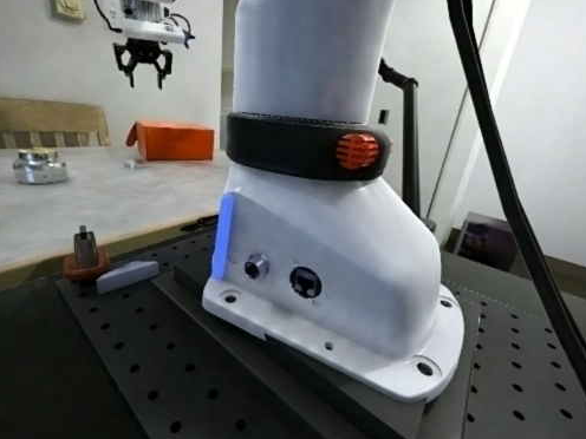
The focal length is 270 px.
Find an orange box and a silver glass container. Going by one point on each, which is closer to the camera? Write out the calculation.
Orange box: at (189, 144), depth ~ 86.4 cm
Silver glass container: at (51, 172), depth ~ 52.7 cm
Comparison: 52.7 < 86.4
Closer to the camera: silver glass container
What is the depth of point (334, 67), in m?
0.162
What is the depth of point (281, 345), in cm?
16.7
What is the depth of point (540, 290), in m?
0.091
